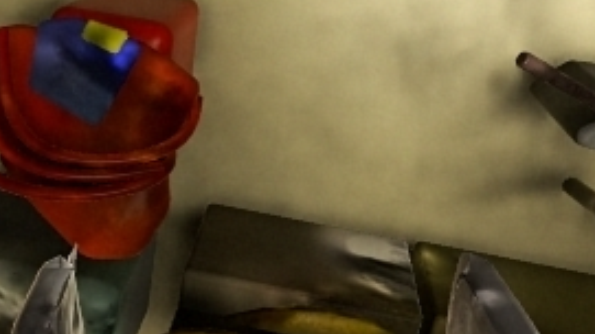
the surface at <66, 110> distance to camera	0.29 metres
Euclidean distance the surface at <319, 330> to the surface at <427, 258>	0.09 metres
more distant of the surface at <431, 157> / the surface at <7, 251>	the surface at <431, 157>
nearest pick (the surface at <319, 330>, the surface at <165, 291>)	the surface at <319, 330>
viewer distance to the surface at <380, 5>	0.38 metres
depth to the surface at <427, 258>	0.41 metres
